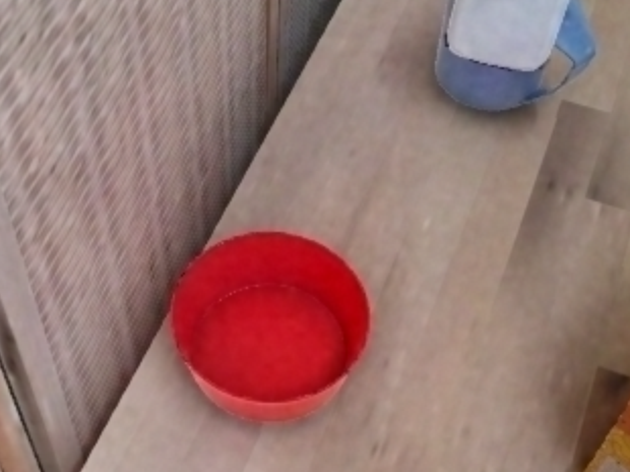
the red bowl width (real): 11.9 centimeters
